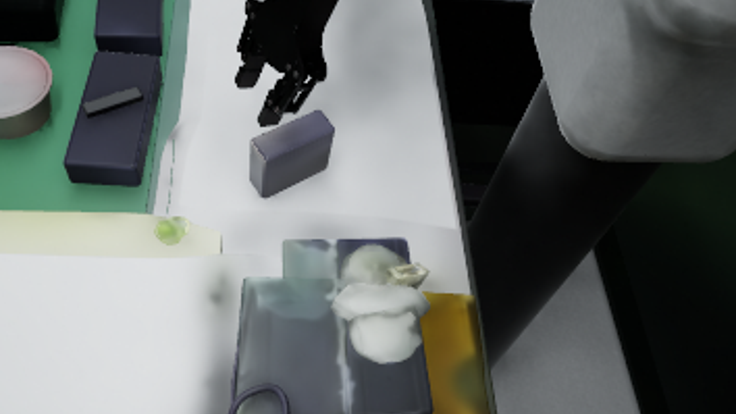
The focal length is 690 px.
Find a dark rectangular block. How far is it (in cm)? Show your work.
Location: (98, 146)
Edge pixels: (77, 111), (151, 127)
Size in pixels = √((151 - 77)² + (127 - 111)²) = 76 px
Actual size ≈ 6.6 cm
Depth = focal length · actual size / size in pixels = 690 · 6.6 / 76 = 59.9 cm
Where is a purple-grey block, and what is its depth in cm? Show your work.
Location: (306, 159)
Edge pixels: (249, 172), (334, 134)
Size in pixels = √((334 - 249)² + (172 - 134)²) = 93 px
Actual size ≈ 8.4 cm
Depth = focal length · actual size / size in pixels = 690 · 8.4 / 93 = 62.3 cm
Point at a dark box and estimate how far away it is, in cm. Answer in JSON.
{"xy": [375, 371], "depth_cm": 48.9}
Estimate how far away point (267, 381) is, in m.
0.475
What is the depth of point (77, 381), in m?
0.484
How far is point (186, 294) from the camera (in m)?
0.533
